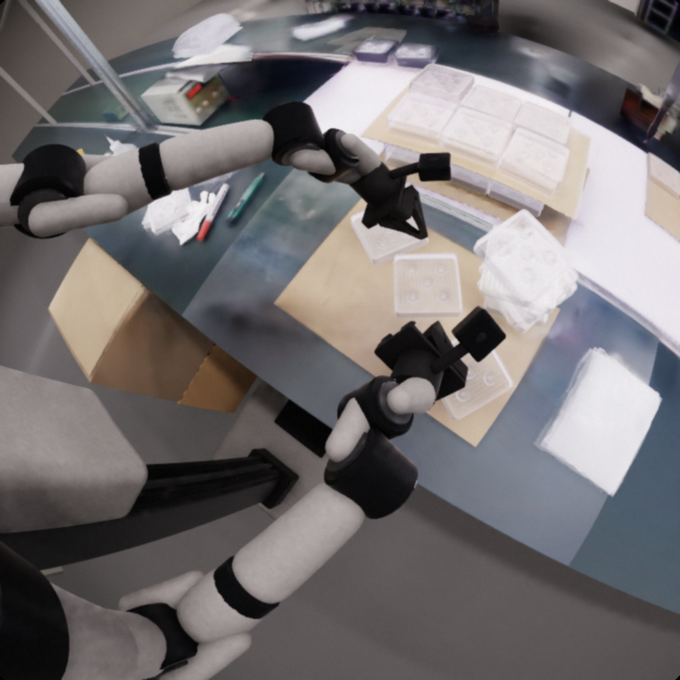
the plastic tray at [531, 246] distance from lens = 353 mm
the off-white power supply at [173, 96] distance from viewpoint = 666 mm
camera depth of the surface at [71, 167] = 217 mm
